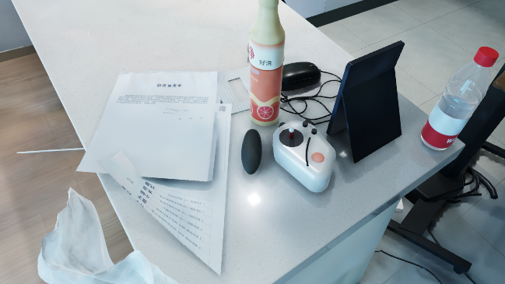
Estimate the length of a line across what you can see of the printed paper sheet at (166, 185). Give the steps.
Physical span: about 15.6 cm
Edges: (117, 182), (226, 189)
Span in pixels = sqrt((226 - 117)^2 + (189 - 182)^2) = 109 px
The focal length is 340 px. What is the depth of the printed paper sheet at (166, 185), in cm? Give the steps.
Depth = focal length * physical span / span in pixels = 340 * 15.6 / 109 = 48.7 cm
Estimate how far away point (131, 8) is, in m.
0.859
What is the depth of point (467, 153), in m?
1.444
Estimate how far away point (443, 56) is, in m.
2.384
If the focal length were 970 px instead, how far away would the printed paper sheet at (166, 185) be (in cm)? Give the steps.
Depth = focal length * physical span / span in pixels = 970 * 15.6 / 109 = 138.8 cm
